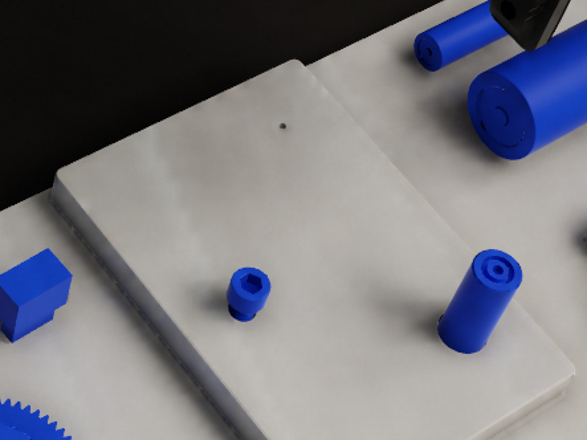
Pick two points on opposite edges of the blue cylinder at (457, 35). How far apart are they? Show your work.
Physical span ≈ 1.5 cm
Endpoints: (449, 19), (467, 55)
Span in the image = √((467 − 449)² + (55 − 19)²) = 40 px
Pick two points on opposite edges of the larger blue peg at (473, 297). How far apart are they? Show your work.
Physical span ≈ 1.6 cm
Endpoints: (457, 288), (502, 314)
Span in the image = √((502 − 457)² + (314 − 288)²) = 52 px
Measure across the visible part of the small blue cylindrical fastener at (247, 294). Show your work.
Physical span ≈ 1.3 cm
Endpoints: (228, 286), (266, 302)
Span in the image = √((266 − 228)² + (302 − 286)²) = 41 px
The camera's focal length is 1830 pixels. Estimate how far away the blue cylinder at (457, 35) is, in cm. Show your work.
Depth = focal length × physical span / span in the image = 1830 × 1.5 / 40 = 68.6 cm
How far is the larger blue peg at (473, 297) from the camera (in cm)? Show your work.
Depth = focal length × physical span / span in the image = 1830 × 1.6 / 52 = 56.3 cm
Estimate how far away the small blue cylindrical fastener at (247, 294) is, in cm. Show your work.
Depth = focal length × physical span / span in the image = 1830 × 1.3 / 41 = 58.0 cm
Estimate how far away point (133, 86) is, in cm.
65.3
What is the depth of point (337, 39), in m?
0.683
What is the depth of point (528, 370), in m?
0.588
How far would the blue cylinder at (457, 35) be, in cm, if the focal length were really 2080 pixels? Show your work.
Depth = focal length × physical span / span in the image = 2080 × 1.5 / 40 = 78.0 cm
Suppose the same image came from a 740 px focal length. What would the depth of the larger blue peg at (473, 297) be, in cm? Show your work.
Depth = focal length × physical span / span in the image = 740 × 1.6 / 52 = 22.8 cm
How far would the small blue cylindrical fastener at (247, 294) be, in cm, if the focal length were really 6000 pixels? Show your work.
Depth = focal length × physical span / span in the image = 6000 × 1.3 / 41 = 190.2 cm
